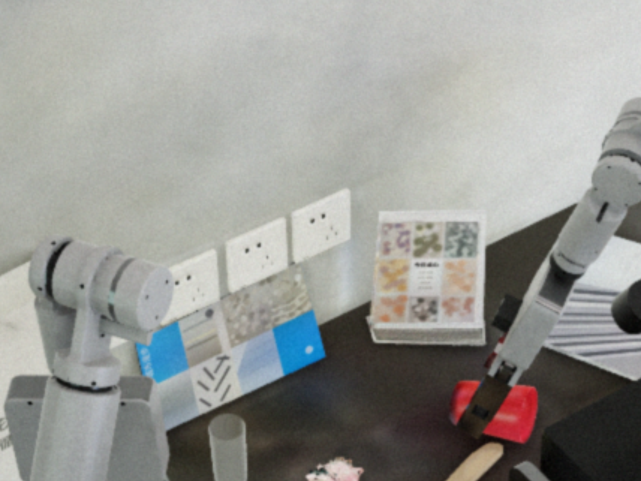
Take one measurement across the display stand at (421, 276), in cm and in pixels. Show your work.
Real span ~ 14.8 cm
Edges: (373, 276), (485, 278)
Apparent span = sqrt((485 - 373)**2 + (278 - 276)**2) = 112 px
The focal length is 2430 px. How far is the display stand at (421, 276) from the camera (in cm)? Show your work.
Distance from the camera = focal length * real span / apparent span = 2430 * 14.8 / 112 = 321.1 cm
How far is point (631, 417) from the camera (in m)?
2.385
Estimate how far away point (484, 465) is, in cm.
311.5
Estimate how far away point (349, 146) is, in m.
3.108
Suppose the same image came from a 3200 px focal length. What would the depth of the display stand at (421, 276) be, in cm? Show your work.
Distance from the camera = focal length * real span / apparent span = 3200 * 14.8 / 112 = 422.9 cm
